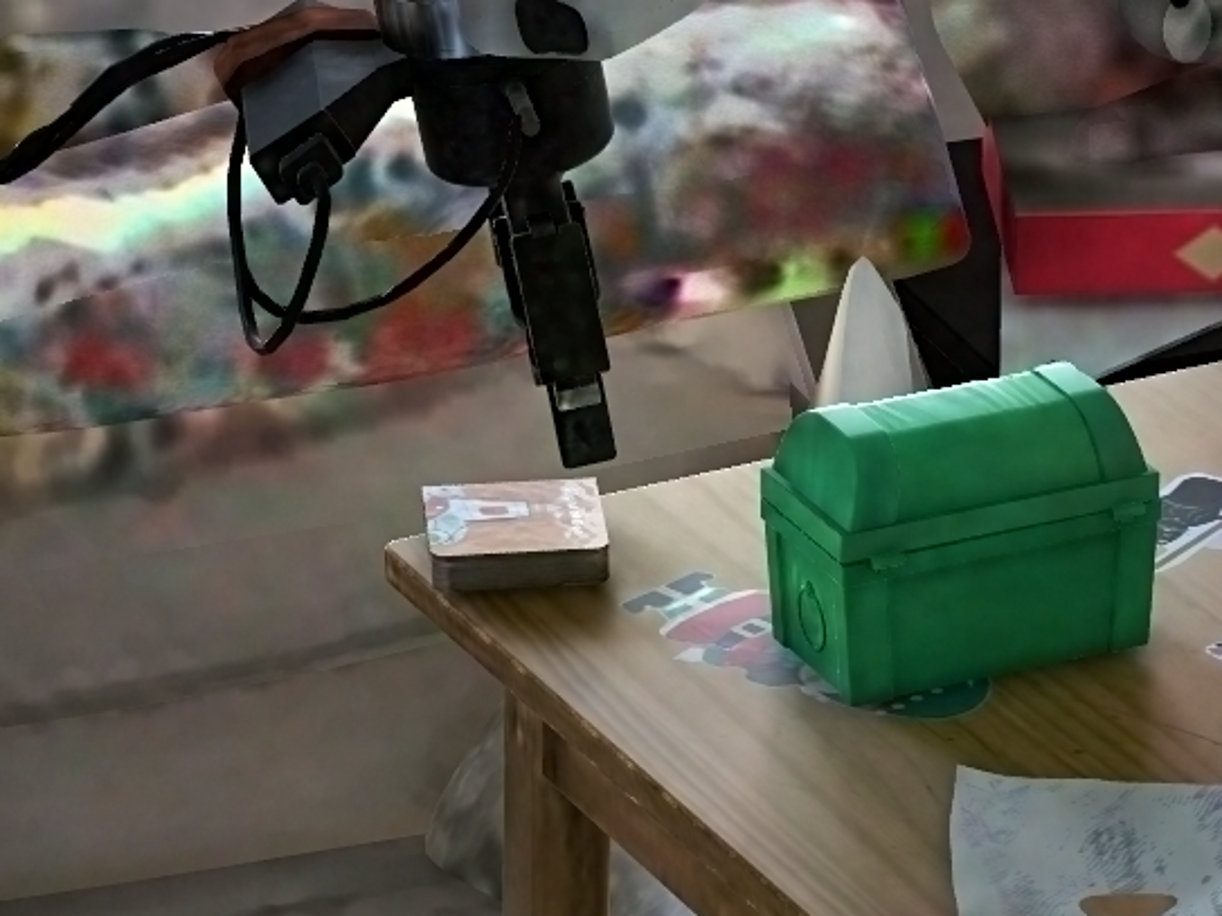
For my lab report, what is the width of the green plastic toy treasure chest in meters?
Answer:
0.15
How far away from the viewer does the tiny board book sit in meters?
Answer:
2.14
What's the camera's distance to the green plastic toy treasure chest in meters?
Answer:
2.03
